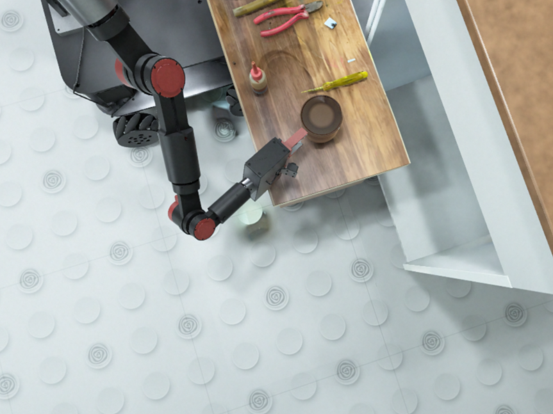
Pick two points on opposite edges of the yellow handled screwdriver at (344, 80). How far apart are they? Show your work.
Physical size ≈ 13.7 cm
Edge pixels: (314, 90), (367, 73)
Size in pixels = √((367 − 314)² + (90 − 73)²) = 56 px
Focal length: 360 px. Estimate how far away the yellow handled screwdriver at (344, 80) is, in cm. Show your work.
Distance = focal length × physical size ÷ size in pixels = 360 × 13.7 ÷ 56 = 88.1 cm
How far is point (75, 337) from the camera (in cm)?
126.3
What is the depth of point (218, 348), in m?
1.274
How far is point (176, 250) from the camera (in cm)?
130.3
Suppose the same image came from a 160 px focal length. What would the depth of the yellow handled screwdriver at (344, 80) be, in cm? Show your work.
Distance = focal length × physical size ÷ size in pixels = 160 × 13.7 ÷ 56 = 39.1 cm
